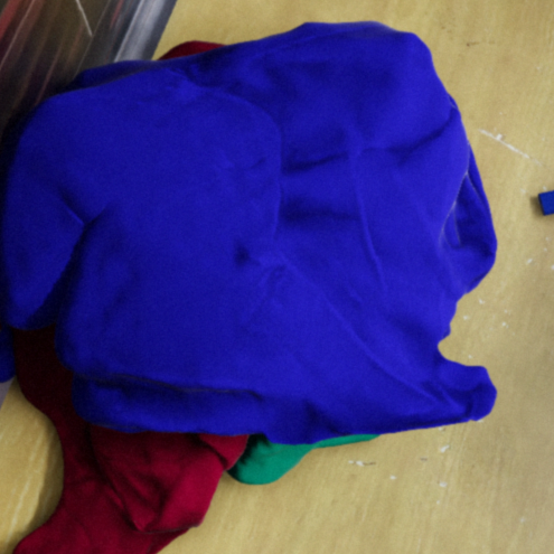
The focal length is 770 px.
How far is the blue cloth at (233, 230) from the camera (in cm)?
47.0
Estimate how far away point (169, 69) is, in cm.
48.5
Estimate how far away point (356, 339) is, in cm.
45.7
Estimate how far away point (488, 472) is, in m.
0.548
